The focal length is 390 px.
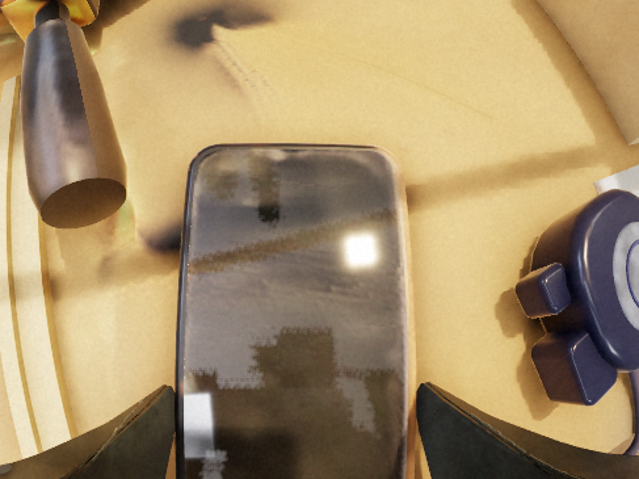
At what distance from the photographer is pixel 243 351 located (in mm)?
122

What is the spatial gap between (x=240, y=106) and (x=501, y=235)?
0.405 feet

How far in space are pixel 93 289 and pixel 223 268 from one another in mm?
56

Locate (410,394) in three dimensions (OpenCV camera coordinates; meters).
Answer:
(0.031, 0.052, 0.123)

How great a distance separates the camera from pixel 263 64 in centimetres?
16.6

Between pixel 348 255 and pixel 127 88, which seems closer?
pixel 348 255

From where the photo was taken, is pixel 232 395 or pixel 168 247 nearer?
pixel 232 395

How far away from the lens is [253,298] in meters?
0.127

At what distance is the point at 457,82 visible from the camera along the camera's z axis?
17.3 cm

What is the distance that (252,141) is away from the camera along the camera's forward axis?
15.4 centimetres

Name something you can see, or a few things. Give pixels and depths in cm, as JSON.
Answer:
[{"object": "dark blue tape measure", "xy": [613, 280], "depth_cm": 11.3}, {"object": "black phone", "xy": [269, 284], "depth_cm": 12.9}]

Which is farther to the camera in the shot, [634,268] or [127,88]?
[127,88]

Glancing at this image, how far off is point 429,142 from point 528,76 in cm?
8.4

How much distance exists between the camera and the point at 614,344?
10.7cm

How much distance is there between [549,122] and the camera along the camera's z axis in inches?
6.80

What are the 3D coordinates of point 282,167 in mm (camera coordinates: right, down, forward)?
(-13, -26, 141)

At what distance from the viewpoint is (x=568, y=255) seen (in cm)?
11.9

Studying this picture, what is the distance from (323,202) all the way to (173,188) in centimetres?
6.0
